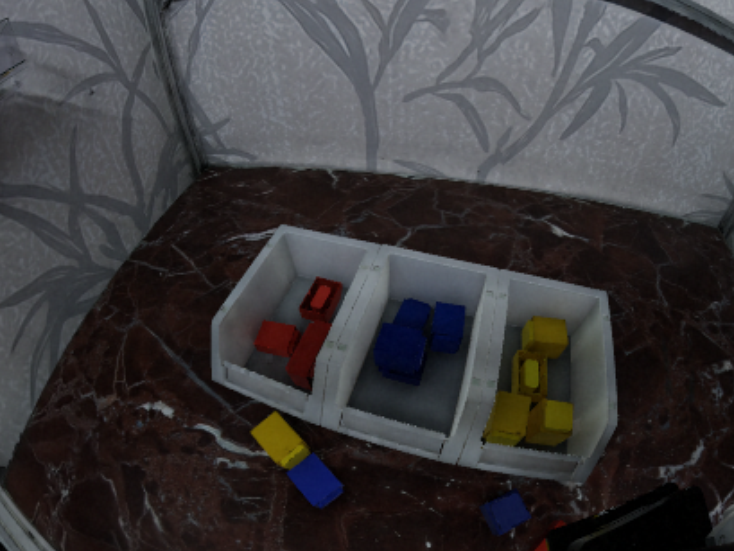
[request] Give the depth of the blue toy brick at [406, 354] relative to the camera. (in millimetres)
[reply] 300 mm
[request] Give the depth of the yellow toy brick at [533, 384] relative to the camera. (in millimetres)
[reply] 294 mm
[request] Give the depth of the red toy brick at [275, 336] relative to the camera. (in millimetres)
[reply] 356 mm
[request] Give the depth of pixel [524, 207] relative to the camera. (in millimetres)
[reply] 506 mm
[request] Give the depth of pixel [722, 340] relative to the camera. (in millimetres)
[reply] 303 mm
